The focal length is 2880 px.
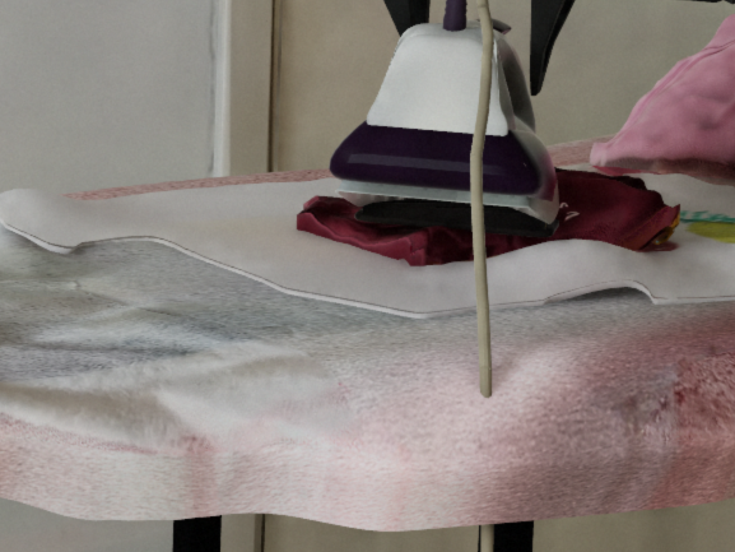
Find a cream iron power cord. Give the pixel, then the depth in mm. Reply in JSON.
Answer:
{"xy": [479, 145], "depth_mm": 1639}

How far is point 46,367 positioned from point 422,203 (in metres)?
0.40

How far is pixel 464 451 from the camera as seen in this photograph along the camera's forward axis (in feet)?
5.04

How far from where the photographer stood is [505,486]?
1.55 meters

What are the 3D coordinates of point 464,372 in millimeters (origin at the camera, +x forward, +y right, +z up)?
(1566, 52, -52)

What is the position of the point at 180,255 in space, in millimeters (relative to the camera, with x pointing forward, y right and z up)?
(1793, -116, 13)

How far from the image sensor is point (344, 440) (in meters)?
1.53

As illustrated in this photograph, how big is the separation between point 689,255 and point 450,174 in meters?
0.19

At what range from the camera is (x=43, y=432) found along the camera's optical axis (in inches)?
57.31

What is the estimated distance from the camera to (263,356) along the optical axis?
155.1 cm

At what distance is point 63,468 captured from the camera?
146.2 cm

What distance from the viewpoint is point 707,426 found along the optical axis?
1580 millimetres

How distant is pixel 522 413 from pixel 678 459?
0.09m

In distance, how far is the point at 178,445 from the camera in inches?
58.89

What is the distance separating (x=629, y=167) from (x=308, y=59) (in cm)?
35.6

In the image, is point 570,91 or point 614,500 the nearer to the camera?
point 614,500
